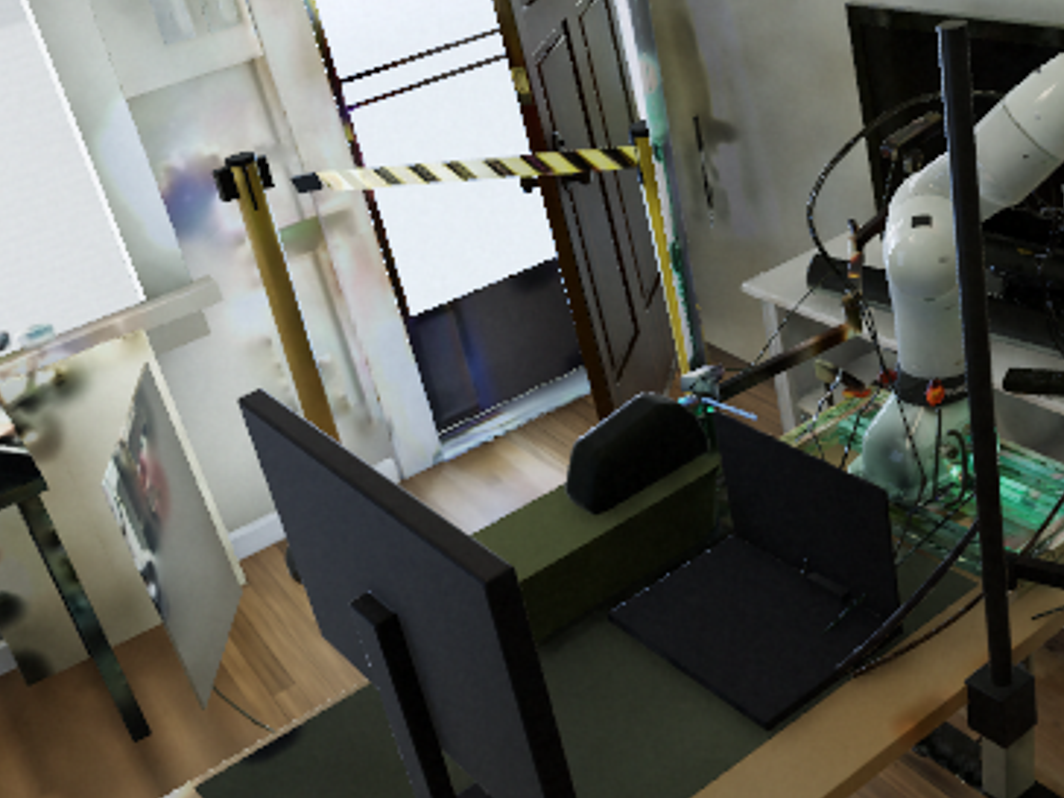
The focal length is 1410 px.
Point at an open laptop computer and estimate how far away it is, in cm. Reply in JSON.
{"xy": [711, 627], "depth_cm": 180.3}
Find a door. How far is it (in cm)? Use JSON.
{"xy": [565, 27], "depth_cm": 336.2}
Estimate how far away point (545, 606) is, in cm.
181.6
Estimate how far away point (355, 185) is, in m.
3.046
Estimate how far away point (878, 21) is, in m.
2.747
